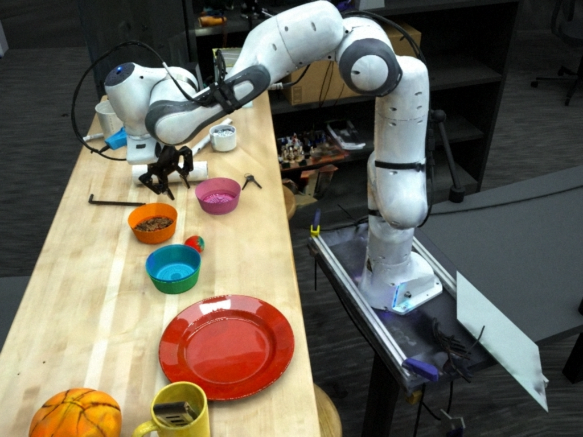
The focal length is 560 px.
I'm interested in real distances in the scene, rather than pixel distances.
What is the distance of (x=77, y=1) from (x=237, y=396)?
1.66 metres

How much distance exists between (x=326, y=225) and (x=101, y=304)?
191.2cm

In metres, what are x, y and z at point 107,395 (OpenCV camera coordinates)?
(-0.301, 0.290, 0.918)

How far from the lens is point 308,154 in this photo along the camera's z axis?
9.186 feet

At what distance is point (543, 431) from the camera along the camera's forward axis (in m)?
2.01

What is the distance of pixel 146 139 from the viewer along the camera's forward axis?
3.885 feet

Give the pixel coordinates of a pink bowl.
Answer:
(216, 201)

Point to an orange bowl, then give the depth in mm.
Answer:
(165,209), 1415 mm

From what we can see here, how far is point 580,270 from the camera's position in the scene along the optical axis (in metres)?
1.54

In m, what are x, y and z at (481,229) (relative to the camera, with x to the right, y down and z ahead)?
(0.575, 0.034, 1.696)

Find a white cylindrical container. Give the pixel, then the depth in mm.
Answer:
[222, 132], 1720 mm

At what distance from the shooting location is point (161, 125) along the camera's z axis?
106.0 centimetres

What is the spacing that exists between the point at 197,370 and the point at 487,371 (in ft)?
5.06

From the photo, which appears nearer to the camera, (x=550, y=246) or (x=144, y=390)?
(x=144, y=390)

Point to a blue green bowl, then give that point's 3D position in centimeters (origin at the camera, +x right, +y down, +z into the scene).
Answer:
(158, 267), at (-29.9, 11.0, 126.6)

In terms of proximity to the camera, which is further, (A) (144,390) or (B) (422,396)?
(B) (422,396)

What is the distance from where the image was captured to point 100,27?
2.10 m

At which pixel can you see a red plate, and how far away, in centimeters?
(201,349), 109.4 centimeters

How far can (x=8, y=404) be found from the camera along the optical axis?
39.40 inches

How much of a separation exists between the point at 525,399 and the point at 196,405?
63.52 inches

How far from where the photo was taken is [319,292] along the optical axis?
8.550 feet

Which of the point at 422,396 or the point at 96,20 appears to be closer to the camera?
the point at 422,396
